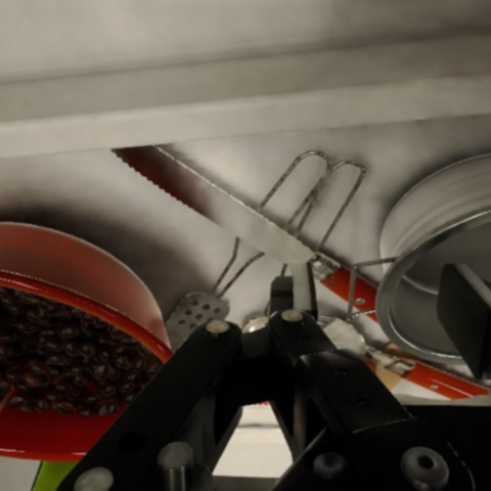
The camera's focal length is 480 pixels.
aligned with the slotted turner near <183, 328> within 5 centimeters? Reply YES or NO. NO
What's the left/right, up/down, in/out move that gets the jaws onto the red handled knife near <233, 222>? Left 5.2 centimeters, up 1.0 centimeters and forward 4.1 centimeters
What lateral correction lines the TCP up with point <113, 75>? Left 8.6 centimeters
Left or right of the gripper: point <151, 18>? Left
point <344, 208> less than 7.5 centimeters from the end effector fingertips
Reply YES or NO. YES
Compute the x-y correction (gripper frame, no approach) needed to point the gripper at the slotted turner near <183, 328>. Left 8.5 centimeters and down 6.3 centimeters
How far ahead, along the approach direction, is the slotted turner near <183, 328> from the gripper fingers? Roughly 7.7 centimeters
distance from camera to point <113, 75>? Roughly 15.4 centimeters
